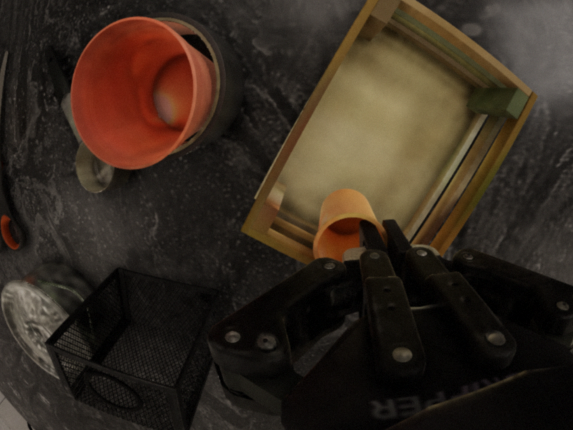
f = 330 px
Input: Is the orange red cup seen at <119, 71> inside 8 cm of the manipulator's finger tips? Format: JSON
Output: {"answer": false}
Input: how far is the light wooden box seen at <409, 119> away from the gripper tips
[cm] Format: JSON
Output: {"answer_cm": 9.3}
Input: Along the gripper's forward direction, how far do the fingertips have left to the scissors seen at <4, 217>? [cm] Format: JSON
Output: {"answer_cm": 6.5}
Input: Please estimate the fingertips' distance from the dark grey tape roll. [cm] Format: JSON
Output: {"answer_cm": 13.1}
Input: Measure the sideways offset of the scissors seen at <4, 217> from the jaws. [cm] Format: JSON Count left as positive.
Output: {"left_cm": 35.2}
